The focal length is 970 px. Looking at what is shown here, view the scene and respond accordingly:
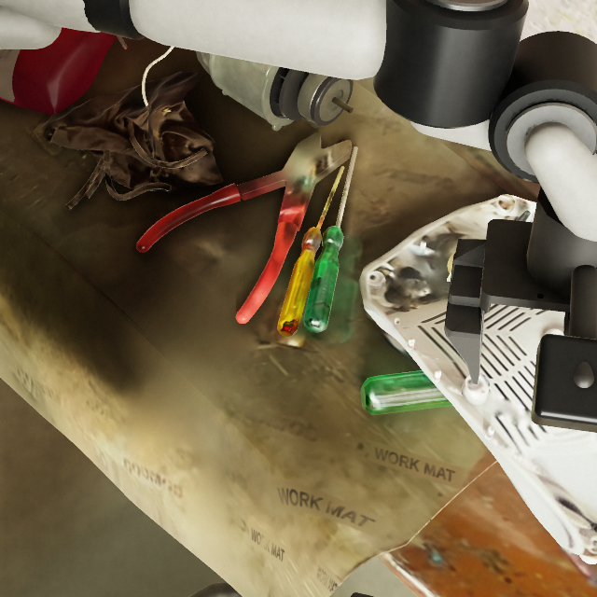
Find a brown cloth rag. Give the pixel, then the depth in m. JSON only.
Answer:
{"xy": [123, 131], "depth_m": 0.959}

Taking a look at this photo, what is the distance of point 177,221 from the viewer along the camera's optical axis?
898mm

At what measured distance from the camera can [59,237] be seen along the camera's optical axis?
917 mm

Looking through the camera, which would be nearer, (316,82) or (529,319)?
(529,319)

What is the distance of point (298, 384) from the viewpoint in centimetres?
81.7

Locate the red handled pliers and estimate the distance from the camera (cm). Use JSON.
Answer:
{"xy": [300, 162], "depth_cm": 92.4}

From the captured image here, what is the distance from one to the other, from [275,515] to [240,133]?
385mm

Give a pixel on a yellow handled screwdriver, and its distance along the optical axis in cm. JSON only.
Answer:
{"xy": [293, 295], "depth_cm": 84.1}

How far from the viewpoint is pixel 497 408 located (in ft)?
2.384

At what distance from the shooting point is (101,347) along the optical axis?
0.902m

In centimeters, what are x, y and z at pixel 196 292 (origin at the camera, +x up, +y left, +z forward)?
(0.5, 9.2, 87.3)

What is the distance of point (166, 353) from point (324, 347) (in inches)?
5.47

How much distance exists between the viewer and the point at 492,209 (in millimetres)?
878

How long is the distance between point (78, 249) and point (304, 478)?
0.314 m

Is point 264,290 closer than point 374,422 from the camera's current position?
No

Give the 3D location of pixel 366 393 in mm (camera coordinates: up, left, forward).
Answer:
(-76, -54, 776)

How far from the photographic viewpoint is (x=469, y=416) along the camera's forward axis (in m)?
0.718

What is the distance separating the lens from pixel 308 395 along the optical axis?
2.660 ft

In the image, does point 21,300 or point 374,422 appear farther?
point 21,300

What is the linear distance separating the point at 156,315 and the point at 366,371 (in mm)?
195

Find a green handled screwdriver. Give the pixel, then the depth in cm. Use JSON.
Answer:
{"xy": [315, 298], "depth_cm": 83.4}
